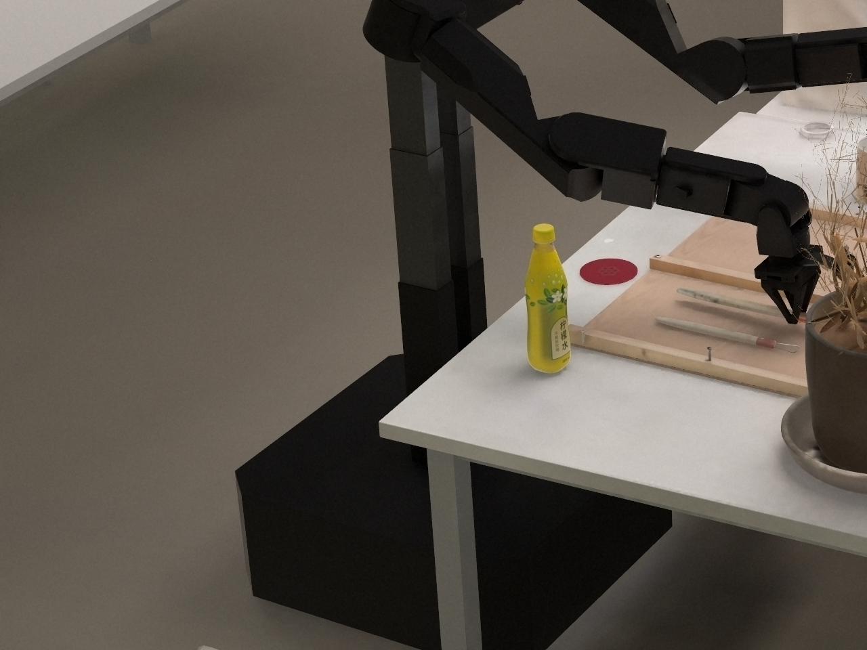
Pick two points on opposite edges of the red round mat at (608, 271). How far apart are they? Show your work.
Actual span ≈ 9.0 cm
Edges: (579, 271), (637, 271)
Apparent span = 637 - 579 = 58 px
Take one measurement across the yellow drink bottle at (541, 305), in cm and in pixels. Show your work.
Actual span ≈ 5.8 cm
Edges: (526, 306), (566, 304)
Apparent span = √((566 - 526)² + (306 - 304)²) = 40 px
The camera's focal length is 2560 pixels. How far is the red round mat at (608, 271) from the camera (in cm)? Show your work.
Depth = focal length · actual span / apparent span = 2560 · 9.0 / 58 = 397.2 cm
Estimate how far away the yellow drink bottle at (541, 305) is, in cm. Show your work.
Depth = focal length · actual span / apparent span = 2560 · 5.8 / 40 = 371.2 cm
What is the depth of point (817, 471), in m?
3.38
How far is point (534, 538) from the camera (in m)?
4.23
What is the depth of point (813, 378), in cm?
337.3
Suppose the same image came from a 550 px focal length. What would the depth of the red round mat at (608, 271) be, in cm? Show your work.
Depth = focal length · actual span / apparent span = 550 · 9.0 / 58 = 85.3 cm
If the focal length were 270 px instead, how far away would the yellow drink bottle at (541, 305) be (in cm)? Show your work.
Depth = focal length · actual span / apparent span = 270 · 5.8 / 40 = 39.1 cm
